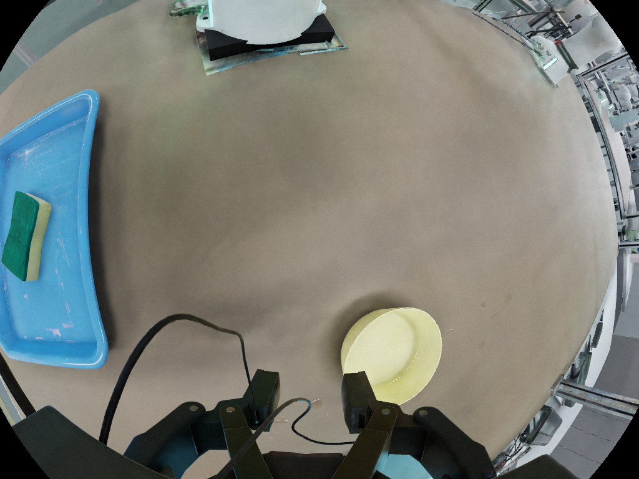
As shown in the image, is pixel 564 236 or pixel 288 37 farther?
pixel 564 236

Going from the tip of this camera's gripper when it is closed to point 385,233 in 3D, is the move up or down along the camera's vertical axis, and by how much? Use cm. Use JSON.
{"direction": "up", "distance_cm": 10.9}

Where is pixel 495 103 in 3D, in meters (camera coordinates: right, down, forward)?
(0.360, -0.278, 0.363)

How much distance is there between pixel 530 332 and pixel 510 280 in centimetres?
16.3

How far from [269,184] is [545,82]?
100.0 centimetres

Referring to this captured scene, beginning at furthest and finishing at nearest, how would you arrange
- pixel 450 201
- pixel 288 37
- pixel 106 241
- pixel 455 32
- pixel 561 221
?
pixel 561 221 > pixel 455 32 > pixel 450 201 > pixel 288 37 > pixel 106 241

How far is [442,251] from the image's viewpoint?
300 millimetres

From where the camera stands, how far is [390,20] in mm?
314

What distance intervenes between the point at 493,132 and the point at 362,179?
0.310 m

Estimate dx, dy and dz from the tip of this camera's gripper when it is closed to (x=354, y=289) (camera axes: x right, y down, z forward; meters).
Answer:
(0.045, -0.048, 0.110)

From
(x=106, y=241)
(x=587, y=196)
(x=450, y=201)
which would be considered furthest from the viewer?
(x=587, y=196)

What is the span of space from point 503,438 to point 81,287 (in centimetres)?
85.6

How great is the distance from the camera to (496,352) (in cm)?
32.6

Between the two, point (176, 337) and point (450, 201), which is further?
point (450, 201)

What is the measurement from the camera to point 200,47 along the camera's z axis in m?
0.235

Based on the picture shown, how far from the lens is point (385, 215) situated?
282 mm

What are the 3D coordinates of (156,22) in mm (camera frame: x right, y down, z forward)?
(-254, -338, 218)

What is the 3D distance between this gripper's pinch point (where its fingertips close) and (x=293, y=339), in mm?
94

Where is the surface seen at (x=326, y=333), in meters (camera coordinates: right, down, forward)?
(0.007, 0.103, 0.258)

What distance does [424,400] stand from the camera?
0.286m

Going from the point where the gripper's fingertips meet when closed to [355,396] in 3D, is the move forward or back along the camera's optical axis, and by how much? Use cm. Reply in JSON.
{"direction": "back", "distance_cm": 3.7}

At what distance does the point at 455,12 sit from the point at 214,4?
23.58 inches

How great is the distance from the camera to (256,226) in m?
0.247

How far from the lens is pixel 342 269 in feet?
0.874

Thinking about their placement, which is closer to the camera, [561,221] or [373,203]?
[373,203]

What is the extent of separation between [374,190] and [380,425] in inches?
9.50

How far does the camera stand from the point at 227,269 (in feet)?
0.780
